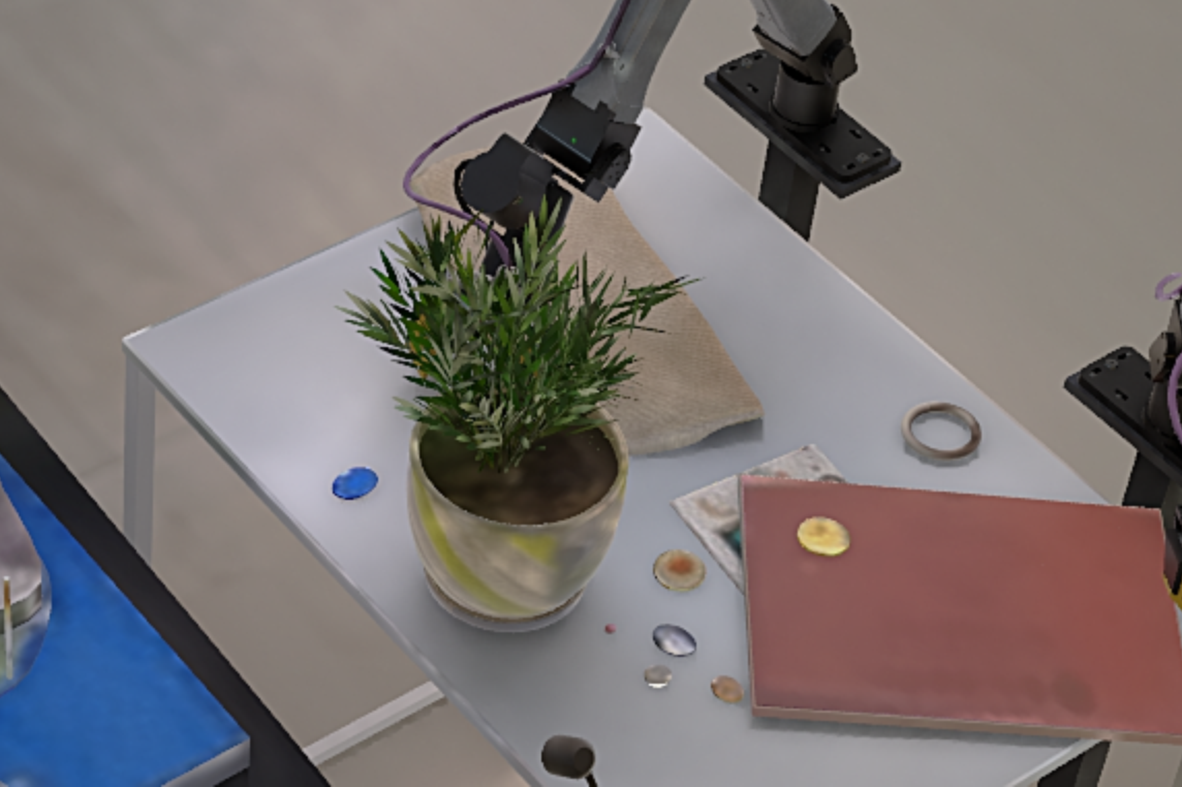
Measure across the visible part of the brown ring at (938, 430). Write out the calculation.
Physical span ≈ 7.4 cm
Edges: (900, 430), (981, 430)
Span in the image = 981 - 900 = 81 px
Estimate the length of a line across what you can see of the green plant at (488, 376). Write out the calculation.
Physical span ≈ 31.1 cm
Edges: (425, 568), (545, 209)
Span in the image = √((545 - 425)² + (568 - 209)²) = 379 px
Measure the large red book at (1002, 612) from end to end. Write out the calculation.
Physical span ≈ 37.4 cm
Edges: (744, 595), (1179, 625)
Span in the image = √((1179 - 744)² + (625 - 595)²) = 436 px
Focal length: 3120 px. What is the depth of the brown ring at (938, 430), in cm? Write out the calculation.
Distance from the camera = focal length · physical span / span in the image = 3120 · 7.4 / 81 = 285.0 cm
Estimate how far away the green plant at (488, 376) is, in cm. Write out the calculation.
Distance from the camera = focal length · physical span / span in the image = 3120 · 31.1 / 379 = 256.0 cm
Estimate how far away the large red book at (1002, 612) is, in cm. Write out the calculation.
Distance from the camera = focal length · physical span / span in the image = 3120 · 37.4 / 436 = 267.6 cm
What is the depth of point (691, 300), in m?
2.911
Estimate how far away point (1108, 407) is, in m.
2.850
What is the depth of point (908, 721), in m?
2.559
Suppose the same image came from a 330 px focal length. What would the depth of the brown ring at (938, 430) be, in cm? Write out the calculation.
Distance from the camera = focal length · physical span / span in the image = 330 · 7.4 / 81 = 30.1 cm
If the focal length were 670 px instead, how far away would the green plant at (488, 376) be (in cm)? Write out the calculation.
Distance from the camera = focal length · physical span / span in the image = 670 · 31.1 / 379 = 55.0 cm
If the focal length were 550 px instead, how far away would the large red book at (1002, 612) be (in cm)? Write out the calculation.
Distance from the camera = focal length · physical span / span in the image = 550 · 37.4 / 436 = 47.2 cm
